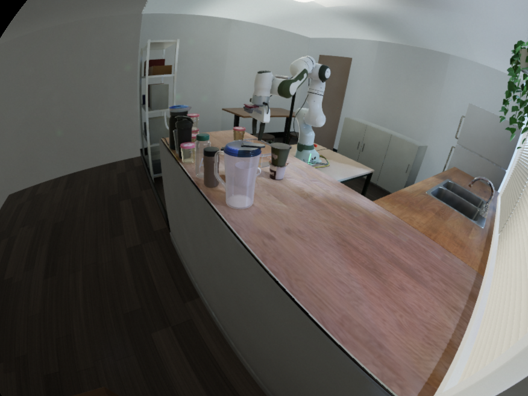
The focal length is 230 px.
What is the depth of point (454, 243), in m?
0.847
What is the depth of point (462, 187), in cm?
157.2
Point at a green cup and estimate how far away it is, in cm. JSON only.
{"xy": [281, 149], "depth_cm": 96.2}
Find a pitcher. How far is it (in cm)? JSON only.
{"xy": [240, 193], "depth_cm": 78.6}
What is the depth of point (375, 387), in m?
0.365
